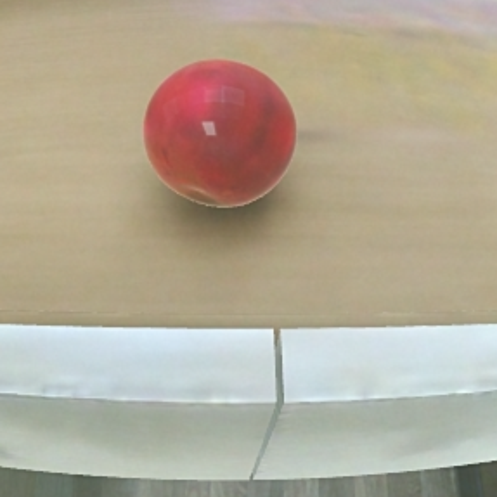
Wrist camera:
Input: Could you tell me the width of the red apple located at <241, 139>?
Output: 74 millimeters
